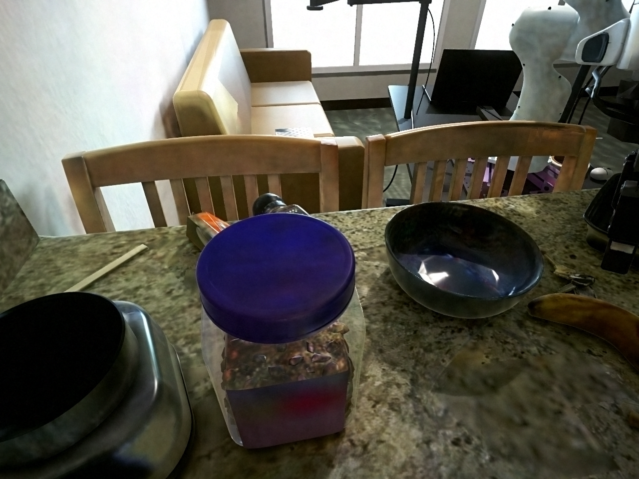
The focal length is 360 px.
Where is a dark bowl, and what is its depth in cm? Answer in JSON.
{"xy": [467, 280], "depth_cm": 47.3}
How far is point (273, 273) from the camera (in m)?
0.251
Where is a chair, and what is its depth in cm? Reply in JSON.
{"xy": [104, 164], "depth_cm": 62.7}
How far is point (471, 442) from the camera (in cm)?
33.0
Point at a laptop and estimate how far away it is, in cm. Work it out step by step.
Pixel: (479, 74)
Edges: (436, 76), (518, 78)
Size in the image = √((518 - 436)² + (78 - 76)²) = 82 px
Actual size ≈ 34.0 cm
Depth = focal length × actual size / size in the image = 360 × 34.0 / 82 = 149.3 cm
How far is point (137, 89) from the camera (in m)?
1.106
